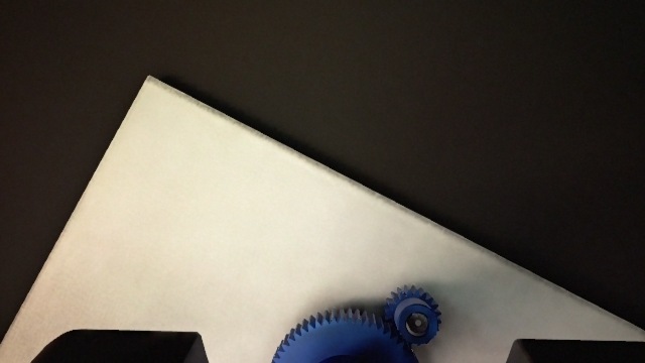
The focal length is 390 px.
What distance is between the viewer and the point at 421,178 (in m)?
0.18

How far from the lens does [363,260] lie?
0.17 metres

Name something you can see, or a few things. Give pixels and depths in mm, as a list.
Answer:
- blue gear (400, 301): 157 mm

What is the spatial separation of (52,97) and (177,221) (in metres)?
0.09

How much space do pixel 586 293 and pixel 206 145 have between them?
7.03 inches

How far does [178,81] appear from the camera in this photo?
0.622ft

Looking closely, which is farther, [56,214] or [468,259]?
[56,214]

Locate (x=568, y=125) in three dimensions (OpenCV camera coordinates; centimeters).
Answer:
(11.0, -2.5, 17.6)

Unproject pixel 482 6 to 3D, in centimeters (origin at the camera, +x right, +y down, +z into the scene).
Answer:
(7.4, -8.1, 18.2)

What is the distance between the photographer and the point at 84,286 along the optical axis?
0.18m

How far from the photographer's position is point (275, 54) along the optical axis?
0.19 m

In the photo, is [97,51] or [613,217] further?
[97,51]

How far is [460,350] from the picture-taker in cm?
16.4

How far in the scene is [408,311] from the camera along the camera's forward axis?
14.7 cm

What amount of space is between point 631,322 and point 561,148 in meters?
0.08

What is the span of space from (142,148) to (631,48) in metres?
0.23

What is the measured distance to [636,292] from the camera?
0.17m
